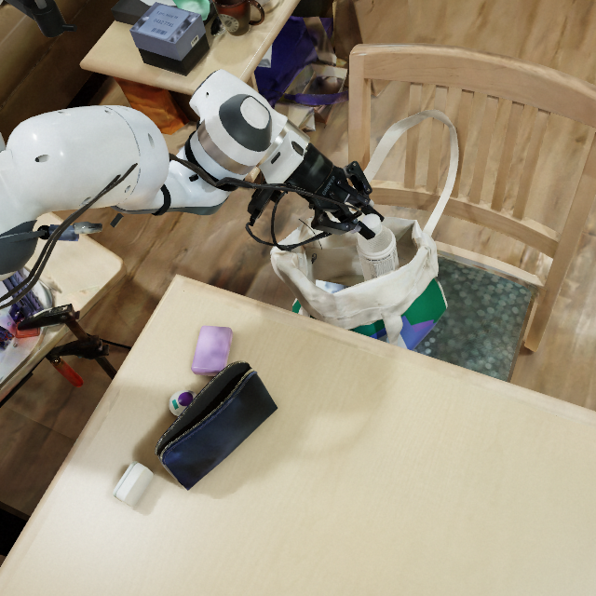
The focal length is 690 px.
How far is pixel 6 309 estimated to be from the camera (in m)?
1.148

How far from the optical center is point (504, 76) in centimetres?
114.2

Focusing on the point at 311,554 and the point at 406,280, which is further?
the point at 406,280

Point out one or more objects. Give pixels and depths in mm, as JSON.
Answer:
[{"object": "purple rounded block", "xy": [216, 353], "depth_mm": 1024}, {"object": "mug", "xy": [236, 14], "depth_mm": 1836}, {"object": "small white container", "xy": [128, 494], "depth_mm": 913}, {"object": "dark blue pouch", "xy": [182, 442], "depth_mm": 872}, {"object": "box", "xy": [173, 65], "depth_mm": 1852}]

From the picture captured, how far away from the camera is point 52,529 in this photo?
0.943 metres

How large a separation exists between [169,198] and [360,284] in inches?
14.18

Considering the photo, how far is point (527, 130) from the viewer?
2173 mm

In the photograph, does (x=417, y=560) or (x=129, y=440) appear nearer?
(x=417, y=560)

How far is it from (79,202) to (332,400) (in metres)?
0.461

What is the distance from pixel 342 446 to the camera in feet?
3.109

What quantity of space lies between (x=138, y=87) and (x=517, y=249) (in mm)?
1250

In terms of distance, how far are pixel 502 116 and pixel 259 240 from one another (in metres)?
1.413

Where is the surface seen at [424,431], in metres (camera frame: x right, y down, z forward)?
(0.174, 0.184, 0.943)

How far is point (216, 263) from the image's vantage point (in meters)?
2.073

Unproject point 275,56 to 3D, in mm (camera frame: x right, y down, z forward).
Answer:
(-72, -768, 2177)

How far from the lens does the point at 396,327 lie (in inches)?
46.38

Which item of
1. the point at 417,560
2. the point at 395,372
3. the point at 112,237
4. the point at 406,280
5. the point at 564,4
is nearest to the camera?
the point at 417,560

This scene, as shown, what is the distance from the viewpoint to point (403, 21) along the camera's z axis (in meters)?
2.295
